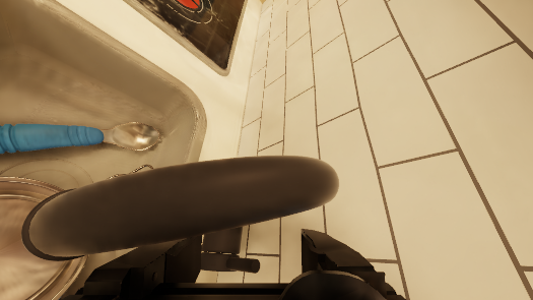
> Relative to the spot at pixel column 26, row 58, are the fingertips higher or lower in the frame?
lower
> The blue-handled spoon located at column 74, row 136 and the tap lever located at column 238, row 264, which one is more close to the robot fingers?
the tap lever
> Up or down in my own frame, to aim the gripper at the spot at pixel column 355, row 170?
up
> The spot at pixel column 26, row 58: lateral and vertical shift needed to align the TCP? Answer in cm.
20 cm left; 14 cm up
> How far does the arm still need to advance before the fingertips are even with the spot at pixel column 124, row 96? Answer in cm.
9 cm
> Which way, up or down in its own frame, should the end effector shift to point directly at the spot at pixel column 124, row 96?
up
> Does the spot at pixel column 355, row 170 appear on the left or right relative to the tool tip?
right
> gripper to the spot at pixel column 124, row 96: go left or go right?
left
